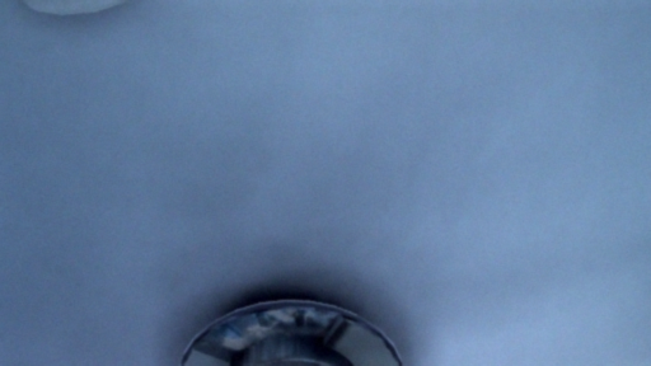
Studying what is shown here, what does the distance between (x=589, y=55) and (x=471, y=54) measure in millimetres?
13

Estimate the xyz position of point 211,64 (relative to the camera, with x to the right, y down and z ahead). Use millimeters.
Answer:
(-12, -13, 83)

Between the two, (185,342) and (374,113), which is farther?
(185,342)

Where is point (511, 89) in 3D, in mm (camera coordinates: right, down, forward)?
(21, -11, 86)

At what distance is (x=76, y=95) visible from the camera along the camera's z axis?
85 mm

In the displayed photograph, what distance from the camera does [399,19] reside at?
3.15 inches

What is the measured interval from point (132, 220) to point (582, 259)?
6.0cm

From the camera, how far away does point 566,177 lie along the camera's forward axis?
94 mm

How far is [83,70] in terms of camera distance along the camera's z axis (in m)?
0.083

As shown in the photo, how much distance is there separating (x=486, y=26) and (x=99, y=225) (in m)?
0.053

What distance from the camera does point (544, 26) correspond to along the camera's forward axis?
0.081 meters

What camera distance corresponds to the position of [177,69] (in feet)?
0.273

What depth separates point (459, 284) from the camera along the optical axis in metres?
0.104

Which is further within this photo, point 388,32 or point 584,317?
point 584,317

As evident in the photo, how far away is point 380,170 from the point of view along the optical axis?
0.092 metres

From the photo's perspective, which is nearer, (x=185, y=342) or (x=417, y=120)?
(x=417, y=120)

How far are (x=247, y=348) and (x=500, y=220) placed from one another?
3.9cm

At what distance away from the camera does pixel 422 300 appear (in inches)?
4.19

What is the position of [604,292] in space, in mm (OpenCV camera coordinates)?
(39, 15, 106)
